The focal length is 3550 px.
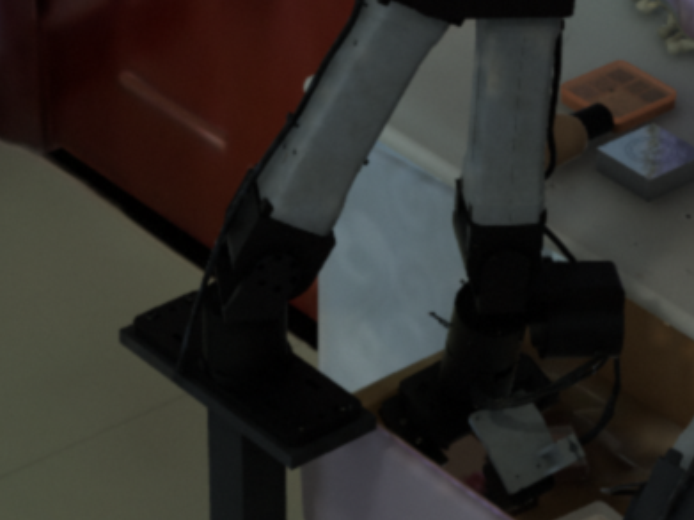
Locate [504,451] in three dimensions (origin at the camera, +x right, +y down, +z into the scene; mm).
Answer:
(120, 145, 2689)

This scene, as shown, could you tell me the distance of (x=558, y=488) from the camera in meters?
2.798

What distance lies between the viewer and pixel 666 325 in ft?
9.301

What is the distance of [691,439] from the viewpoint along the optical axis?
229.7 cm

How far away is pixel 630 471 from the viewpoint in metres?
2.818

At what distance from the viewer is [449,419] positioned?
270.6cm

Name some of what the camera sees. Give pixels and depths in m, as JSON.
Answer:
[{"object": "lavender cosmetic box", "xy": [662, 162], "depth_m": 2.884}]

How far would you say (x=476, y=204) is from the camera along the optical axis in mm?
2570

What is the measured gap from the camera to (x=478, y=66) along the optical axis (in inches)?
99.56

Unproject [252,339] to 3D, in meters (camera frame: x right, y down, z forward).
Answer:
(-0.069, 0.059, 2.607)

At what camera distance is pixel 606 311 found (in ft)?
8.697

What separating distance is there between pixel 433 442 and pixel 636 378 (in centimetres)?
24.1
